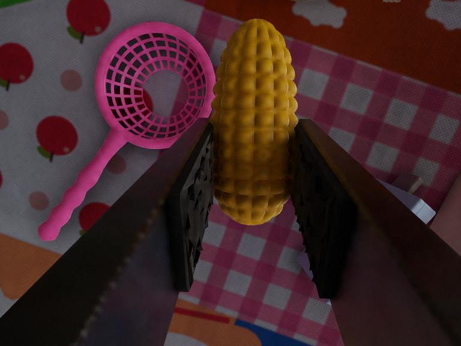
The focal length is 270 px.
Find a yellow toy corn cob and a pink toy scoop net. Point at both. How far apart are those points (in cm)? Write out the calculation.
Yellow toy corn cob: pixel (254, 140), depth: about 7.6 cm
Pink toy scoop net: pixel (120, 137), depth: about 16.1 cm
Gap across the image: about 7.3 cm
Depth gap = 16.1 - 7.6 = 8.5 cm
Straight-line distance = sqrt(gap across the image^2 + depth gap^2) = sqrt(7.3^2 + 8.5^2) = 11.2 cm
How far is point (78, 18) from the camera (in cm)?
17.9
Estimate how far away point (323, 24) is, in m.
0.171
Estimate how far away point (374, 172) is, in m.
0.180
